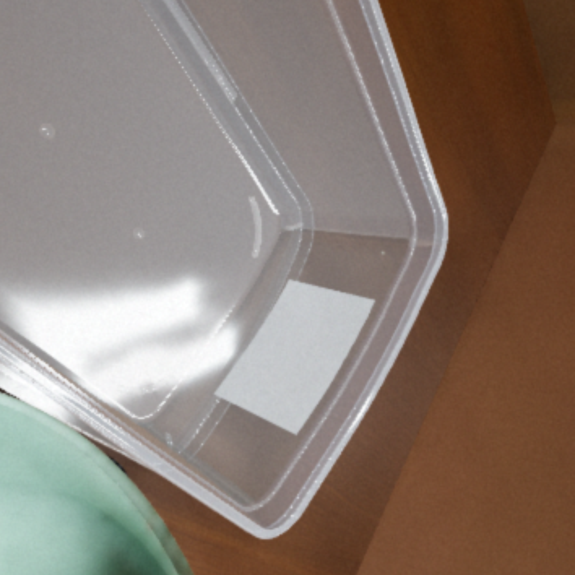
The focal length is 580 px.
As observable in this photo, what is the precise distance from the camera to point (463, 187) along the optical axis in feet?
1.820

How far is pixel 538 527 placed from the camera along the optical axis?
47.1 cm

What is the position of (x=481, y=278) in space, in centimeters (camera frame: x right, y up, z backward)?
(18.9, 0.5, -61.3)

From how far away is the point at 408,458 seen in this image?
1.817 feet

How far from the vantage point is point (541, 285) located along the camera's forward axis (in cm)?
58.5

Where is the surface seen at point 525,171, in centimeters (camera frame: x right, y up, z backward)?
(23.8, 11.3, -64.9)

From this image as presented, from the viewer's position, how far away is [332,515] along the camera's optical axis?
47.2 centimetres

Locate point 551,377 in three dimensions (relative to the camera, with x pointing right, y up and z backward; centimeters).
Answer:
(22.6, -8.1, -53.2)

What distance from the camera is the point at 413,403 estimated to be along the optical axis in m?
0.547

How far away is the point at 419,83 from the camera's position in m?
0.476

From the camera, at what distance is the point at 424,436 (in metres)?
0.559

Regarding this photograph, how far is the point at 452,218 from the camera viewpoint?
1.797ft
